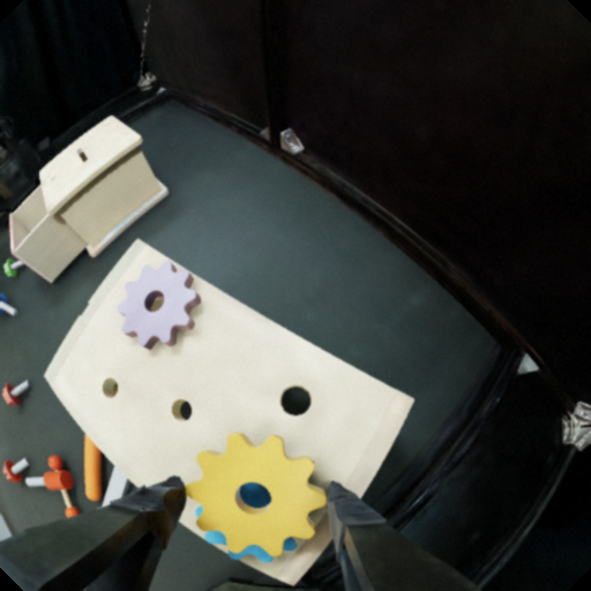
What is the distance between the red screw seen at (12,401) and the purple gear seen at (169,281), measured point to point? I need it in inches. I get 13.6 inches.
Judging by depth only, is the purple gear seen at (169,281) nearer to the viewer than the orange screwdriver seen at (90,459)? Yes
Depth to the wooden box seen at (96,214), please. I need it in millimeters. 289 millimeters from the camera.
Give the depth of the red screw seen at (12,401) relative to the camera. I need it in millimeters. It's 210 millimeters away.
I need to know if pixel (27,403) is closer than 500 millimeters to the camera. Yes
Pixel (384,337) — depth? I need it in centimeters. Somewhere near 27.5 centimeters.
